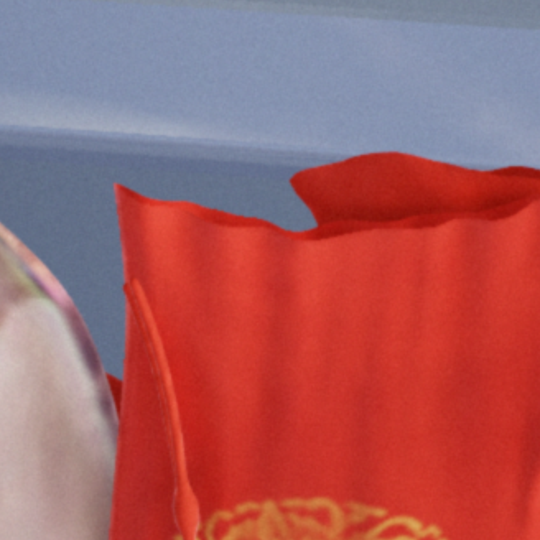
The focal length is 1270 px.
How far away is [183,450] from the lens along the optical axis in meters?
0.232

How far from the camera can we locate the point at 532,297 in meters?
0.221

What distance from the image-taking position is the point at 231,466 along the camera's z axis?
0.237 meters

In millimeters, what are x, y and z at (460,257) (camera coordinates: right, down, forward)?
(33, -2, 218)

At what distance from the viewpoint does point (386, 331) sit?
0.222 meters

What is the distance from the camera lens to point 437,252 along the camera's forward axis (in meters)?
0.216

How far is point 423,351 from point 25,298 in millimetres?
74

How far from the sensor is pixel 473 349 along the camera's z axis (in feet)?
0.739

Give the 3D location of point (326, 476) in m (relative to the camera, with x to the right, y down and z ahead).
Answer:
(0.011, 0.038, 0.235)

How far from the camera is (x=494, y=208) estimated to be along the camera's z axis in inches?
8.59

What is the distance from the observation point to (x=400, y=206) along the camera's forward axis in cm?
22.4

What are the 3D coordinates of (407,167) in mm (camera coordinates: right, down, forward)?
(24, -18, 221)

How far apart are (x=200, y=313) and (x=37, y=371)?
0.040 metres

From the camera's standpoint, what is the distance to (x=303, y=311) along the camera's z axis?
0.723ft

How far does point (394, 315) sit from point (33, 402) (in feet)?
0.239
